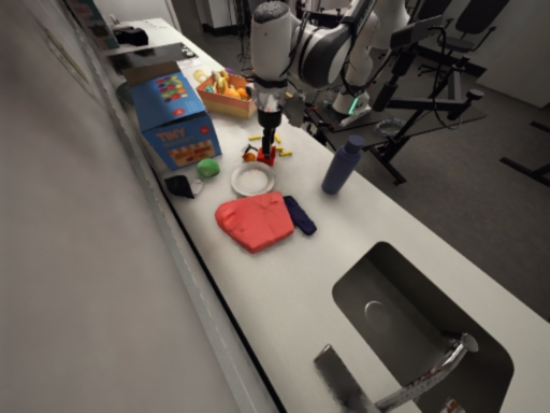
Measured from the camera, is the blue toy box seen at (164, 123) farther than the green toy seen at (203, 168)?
no
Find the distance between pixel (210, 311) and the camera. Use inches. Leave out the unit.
12.1
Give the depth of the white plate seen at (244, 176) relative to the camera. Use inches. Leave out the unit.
23.1
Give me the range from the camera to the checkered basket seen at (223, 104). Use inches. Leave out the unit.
28.6
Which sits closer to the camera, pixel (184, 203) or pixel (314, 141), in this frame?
pixel (184, 203)
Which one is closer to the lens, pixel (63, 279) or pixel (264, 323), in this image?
pixel (63, 279)
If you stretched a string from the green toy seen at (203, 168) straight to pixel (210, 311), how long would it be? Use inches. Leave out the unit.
16.7
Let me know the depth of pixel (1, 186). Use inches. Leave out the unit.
4.9
